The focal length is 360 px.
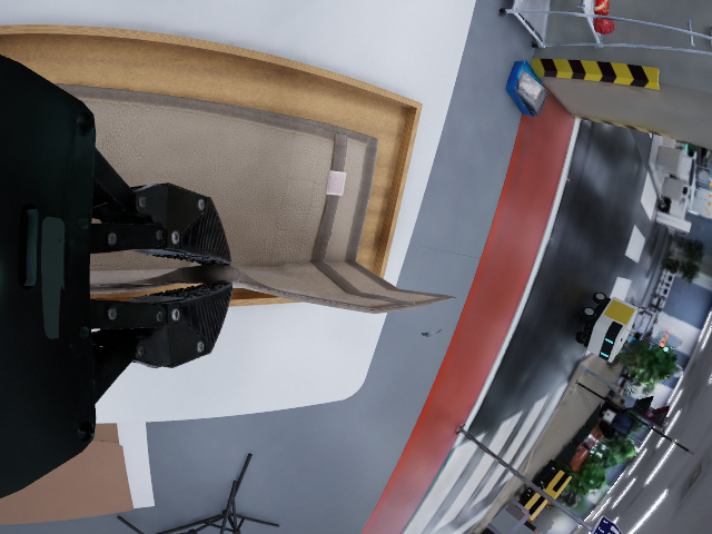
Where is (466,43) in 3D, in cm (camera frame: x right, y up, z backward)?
(53.2, 107.3, -145.7)

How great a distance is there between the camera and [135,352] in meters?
0.099

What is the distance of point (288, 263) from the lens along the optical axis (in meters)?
0.406

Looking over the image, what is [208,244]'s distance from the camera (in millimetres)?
155

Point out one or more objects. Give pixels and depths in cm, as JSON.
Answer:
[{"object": "rack", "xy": [536, 11], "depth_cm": 134.6}, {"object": "blue bin", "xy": [513, 88], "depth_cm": 167.3}, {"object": "tripod", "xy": [237, 531], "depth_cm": 148.5}, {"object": "wooden tray", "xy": [114, 65], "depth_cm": 23.3}]

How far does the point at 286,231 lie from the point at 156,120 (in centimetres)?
18.2

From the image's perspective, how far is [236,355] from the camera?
423 millimetres

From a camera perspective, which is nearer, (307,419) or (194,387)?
(194,387)

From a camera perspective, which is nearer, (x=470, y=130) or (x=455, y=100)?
(x=455, y=100)

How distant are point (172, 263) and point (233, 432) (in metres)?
1.418

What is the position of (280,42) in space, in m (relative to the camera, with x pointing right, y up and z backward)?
(-0.077, 0.230, -0.318)

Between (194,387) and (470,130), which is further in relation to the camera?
(470,130)

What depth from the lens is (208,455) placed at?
1427mm

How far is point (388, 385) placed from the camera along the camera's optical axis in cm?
200.3

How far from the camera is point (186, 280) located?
7.18 inches

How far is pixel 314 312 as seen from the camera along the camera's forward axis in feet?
1.537

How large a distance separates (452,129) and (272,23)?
145.6cm

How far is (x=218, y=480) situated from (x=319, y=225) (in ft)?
5.575
